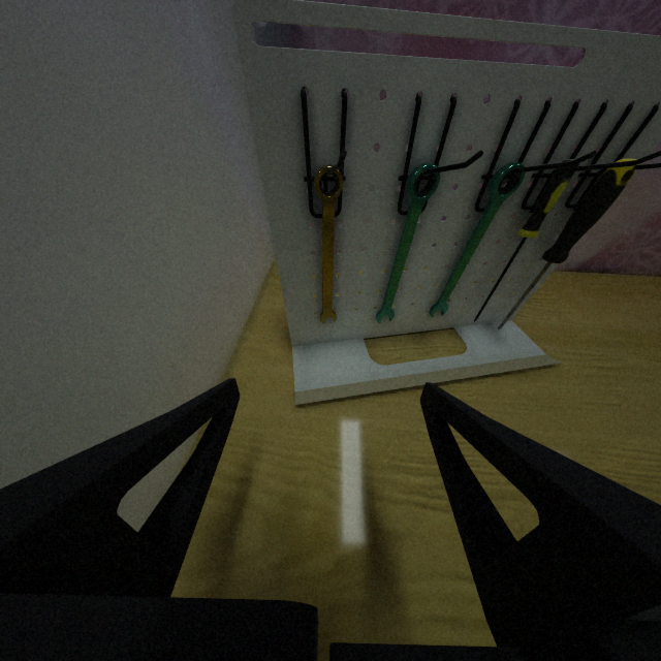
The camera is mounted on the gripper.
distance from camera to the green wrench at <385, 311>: 264 mm
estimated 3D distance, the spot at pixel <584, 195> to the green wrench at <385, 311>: 218 mm
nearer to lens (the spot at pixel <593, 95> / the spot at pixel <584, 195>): the spot at pixel <593, 95>
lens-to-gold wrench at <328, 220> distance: 174 mm
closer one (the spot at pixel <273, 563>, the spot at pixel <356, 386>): the spot at pixel <273, 563>
